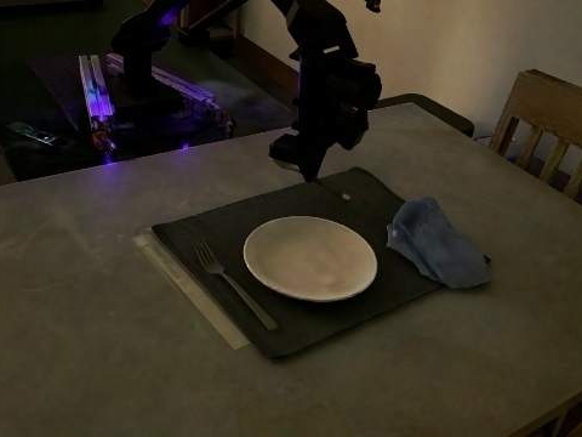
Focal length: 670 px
Q: The silver fork at (x=263, y=316) is it farther from camera than the white plate at (x=296, y=244)? (Y/N)
A: N
Q: Which has more distance from the camera: the spot at pixel (x=415, y=54) or the blue cloth napkin at (x=426, y=249)?
A: the spot at pixel (x=415, y=54)
Q: Guess how far the spot at pixel (x=403, y=9) is from the lens.
A: approx. 2.64 metres
Q: Need depth of the spot at pixel (x=13, y=134) from the camera.
A: approx. 1.27 metres
Q: Depth order question: does the spot at pixel (x=240, y=396) come after the spot at pixel (x=132, y=35) going away from the camera? (Y/N)
A: N
Q: Could you work out the distance between the blue cloth napkin at (x=426, y=249) and the white plate at (x=296, y=244)?
A: approx. 0.20 metres
